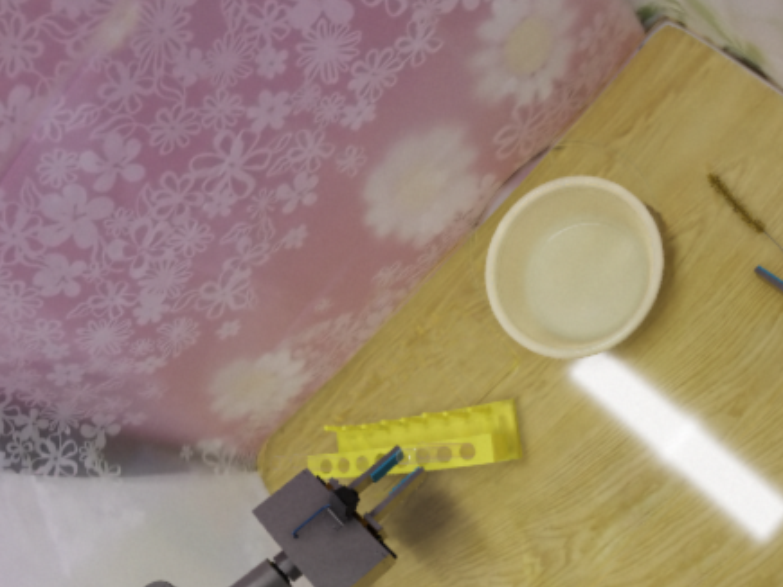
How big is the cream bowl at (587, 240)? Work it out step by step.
True size ≈ 22.6 cm
Edges: (532, 350), (616, 183)
Size in pixels = √((616 - 532)² + (350 - 183)²) = 187 px
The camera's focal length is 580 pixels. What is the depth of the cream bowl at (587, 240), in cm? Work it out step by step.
Depth = focal length × true size / size in pixels = 580 × 22.6 / 187 = 70.1 cm
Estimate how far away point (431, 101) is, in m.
0.673
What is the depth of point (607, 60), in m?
0.784
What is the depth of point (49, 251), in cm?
49.8
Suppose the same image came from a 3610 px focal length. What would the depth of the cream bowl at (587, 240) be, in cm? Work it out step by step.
Depth = focal length × true size / size in pixels = 3610 × 22.6 / 187 = 436.3 cm
